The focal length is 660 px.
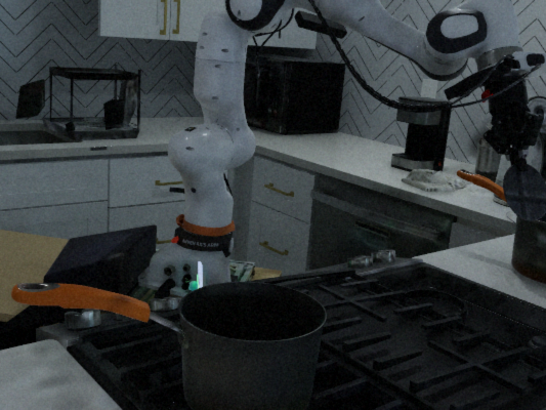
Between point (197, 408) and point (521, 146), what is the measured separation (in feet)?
2.68

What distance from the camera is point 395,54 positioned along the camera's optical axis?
2865mm

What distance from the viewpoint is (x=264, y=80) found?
2921 mm

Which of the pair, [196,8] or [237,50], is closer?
[237,50]

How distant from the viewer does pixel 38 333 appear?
101.7 cm

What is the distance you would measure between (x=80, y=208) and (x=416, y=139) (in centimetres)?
125.3

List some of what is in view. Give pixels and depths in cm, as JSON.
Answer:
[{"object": "metal grate", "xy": [360, 341], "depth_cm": 90.1}, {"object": "pot", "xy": [216, 330], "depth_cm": 82.7}, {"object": "dish towel", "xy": [423, 174], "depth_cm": 212.4}, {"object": "range knob", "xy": [87, 318], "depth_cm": 98.1}]

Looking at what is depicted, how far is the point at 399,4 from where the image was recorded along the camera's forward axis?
282.5 cm

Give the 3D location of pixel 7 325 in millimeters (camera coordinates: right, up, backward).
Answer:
(-520, -236, -1301)

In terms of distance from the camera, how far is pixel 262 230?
106.70 inches

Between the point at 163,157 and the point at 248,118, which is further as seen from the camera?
the point at 248,118

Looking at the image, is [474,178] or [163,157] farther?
[163,157]

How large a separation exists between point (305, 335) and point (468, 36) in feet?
2.58

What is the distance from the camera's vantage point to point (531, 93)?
2.39 m

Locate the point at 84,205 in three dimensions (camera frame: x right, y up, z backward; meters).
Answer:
(-0.684, -0.002, -2.408)

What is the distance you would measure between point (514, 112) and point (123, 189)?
1.61m

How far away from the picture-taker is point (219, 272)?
153.5 cm

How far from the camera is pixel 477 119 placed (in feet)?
8.45
